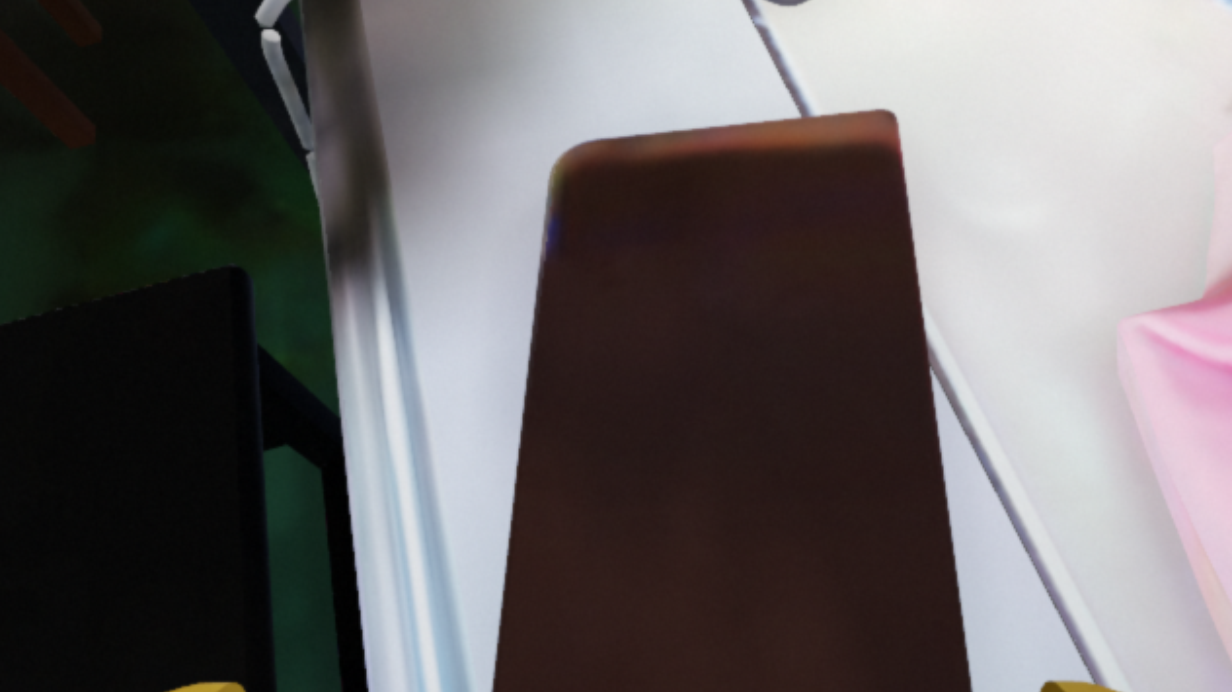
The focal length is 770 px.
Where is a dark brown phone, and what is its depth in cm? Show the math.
Pixel: (798, 587)
Endpoints: (518, 456), (941, 456)
Size in the image = 941 - 518 = 423 px
Real size ~ 7.6 cm
Distance from the camera = focal length * real size / size in the image = 770 * 7.6 / 423 = 13.8 cm
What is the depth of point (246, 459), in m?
0.482
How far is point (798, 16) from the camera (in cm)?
20.0
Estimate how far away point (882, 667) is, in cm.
12.1
